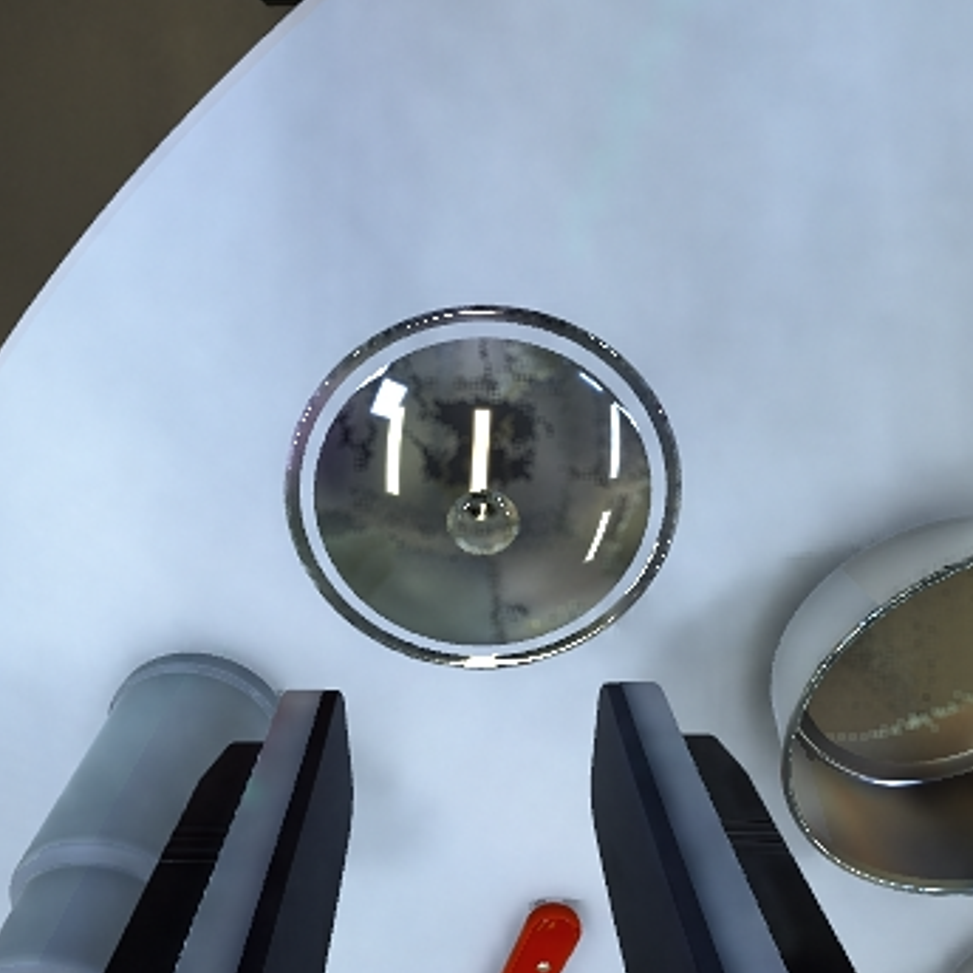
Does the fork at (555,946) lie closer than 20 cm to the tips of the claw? yes
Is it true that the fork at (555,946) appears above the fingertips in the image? No.
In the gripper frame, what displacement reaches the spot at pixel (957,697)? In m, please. The hand-frame displacement from the fingertips to the spot at pixel (957,697) is 0.128 m right, 0.055 m down and 0.072 m forward.
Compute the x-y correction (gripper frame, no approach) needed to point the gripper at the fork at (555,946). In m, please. Aligning the claw with the fork at (555,946) in the gripper's frame takes 0.027 m right and 0.143 m down.
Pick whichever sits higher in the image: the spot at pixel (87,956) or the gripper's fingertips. The gripper's fingertips are higher in the image.
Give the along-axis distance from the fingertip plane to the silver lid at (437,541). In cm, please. It's 6.6 cm.
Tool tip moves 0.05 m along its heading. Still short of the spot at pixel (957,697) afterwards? yes
